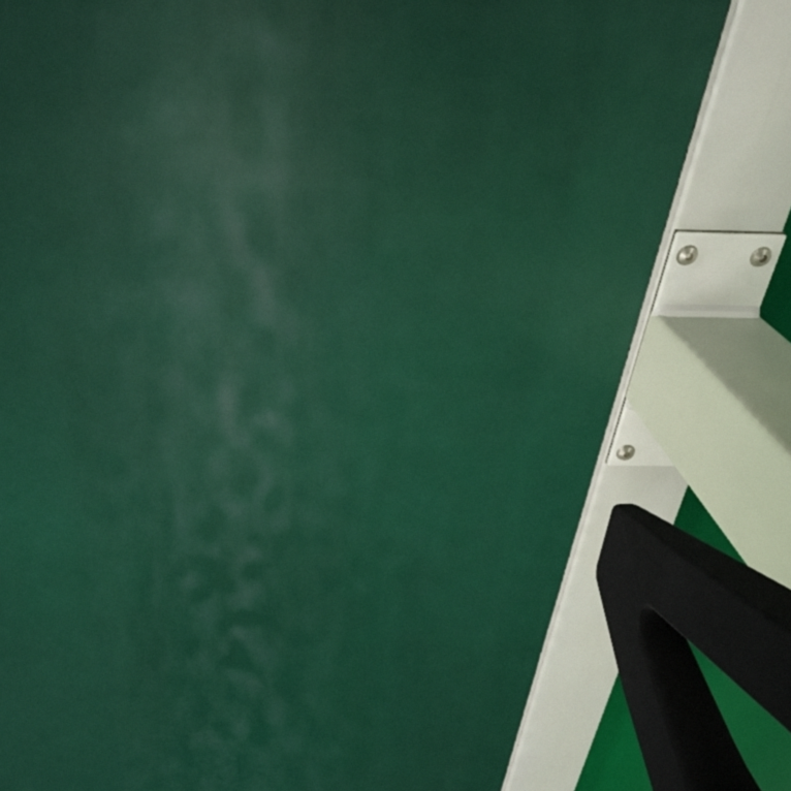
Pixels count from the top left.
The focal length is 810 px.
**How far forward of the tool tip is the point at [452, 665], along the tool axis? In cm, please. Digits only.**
17.5

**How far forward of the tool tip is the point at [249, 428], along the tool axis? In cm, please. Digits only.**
17.3

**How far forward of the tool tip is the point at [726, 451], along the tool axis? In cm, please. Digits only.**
11.0

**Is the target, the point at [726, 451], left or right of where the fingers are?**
right

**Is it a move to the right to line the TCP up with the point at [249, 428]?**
No

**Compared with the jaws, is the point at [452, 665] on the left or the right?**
right

